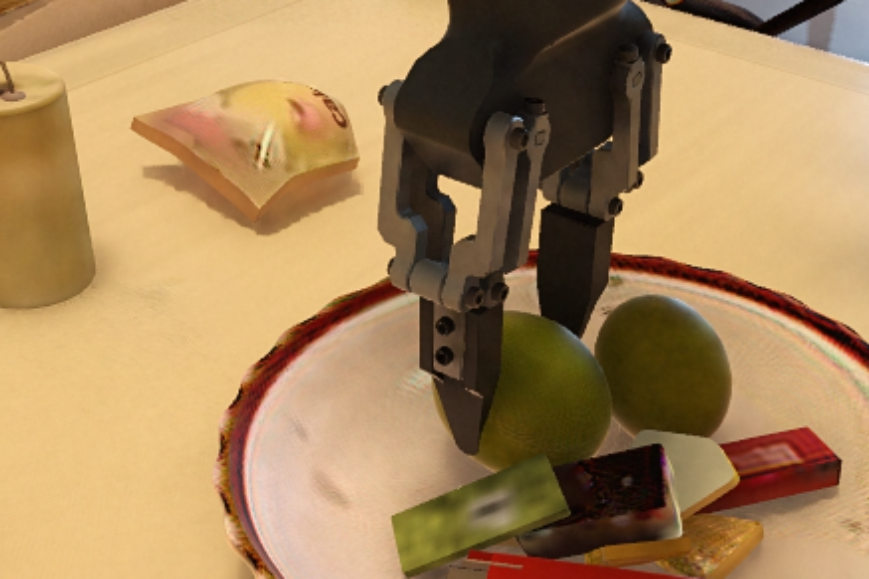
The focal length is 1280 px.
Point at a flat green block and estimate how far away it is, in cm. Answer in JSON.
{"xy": [510, 498], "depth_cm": 37.7}
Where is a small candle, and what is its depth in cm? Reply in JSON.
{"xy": [24, 182], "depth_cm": 47.3}
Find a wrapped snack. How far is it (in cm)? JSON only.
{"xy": [263, 144], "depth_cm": 55.9}
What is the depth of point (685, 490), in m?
0.38
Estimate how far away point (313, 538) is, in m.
0.38
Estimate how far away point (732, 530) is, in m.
0.39
